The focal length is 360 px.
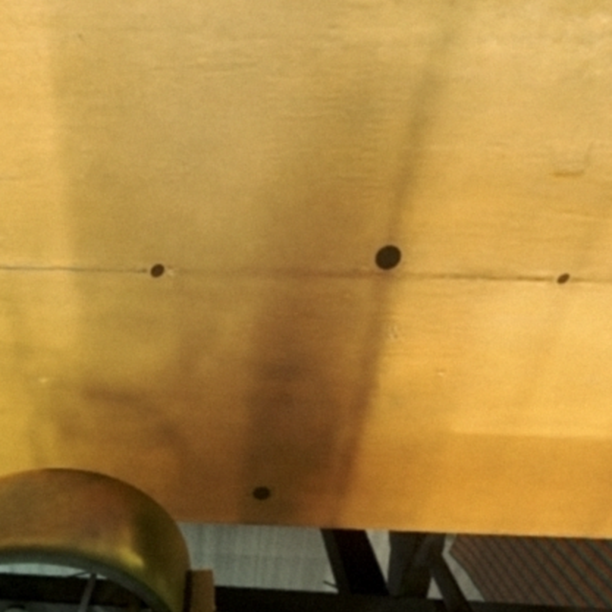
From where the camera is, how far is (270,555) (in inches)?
59.65

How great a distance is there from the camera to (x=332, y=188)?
13.8cm

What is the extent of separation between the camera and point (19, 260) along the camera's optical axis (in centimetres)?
11.4

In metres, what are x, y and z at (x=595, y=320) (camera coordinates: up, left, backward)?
(-0.004, -0.105, -0.190)

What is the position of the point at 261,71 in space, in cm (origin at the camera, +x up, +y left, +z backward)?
(7.8, 1.8, -11.7)

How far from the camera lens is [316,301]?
0.155 metres

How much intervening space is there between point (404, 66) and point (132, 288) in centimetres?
12.2

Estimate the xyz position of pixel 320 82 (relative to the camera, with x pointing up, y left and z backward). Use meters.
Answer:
(0.075, 0.000, -0.123)

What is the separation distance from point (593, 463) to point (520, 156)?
15.7cm

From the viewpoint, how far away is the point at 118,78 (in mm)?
104

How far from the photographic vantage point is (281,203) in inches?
5.32

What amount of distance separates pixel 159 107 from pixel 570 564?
1289mm

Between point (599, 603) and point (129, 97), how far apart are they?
1287mm

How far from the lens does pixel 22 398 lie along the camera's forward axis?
13.6cm

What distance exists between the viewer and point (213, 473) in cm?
17.8

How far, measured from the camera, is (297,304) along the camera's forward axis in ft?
0.502

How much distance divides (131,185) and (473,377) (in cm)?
16.6
